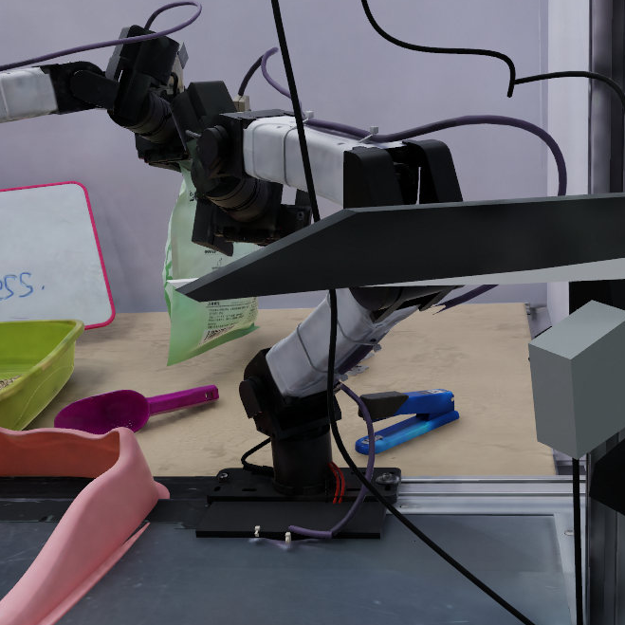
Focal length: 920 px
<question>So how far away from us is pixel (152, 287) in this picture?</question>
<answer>180.2cm.</answer>
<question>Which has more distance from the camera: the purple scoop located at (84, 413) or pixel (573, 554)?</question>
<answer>The purple scoop located at (84, 413).</answer>
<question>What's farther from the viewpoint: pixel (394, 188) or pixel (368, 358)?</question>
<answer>Pixel (368, 358).</answer>
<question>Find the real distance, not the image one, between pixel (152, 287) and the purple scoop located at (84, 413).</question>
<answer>64.5cm.</answer>
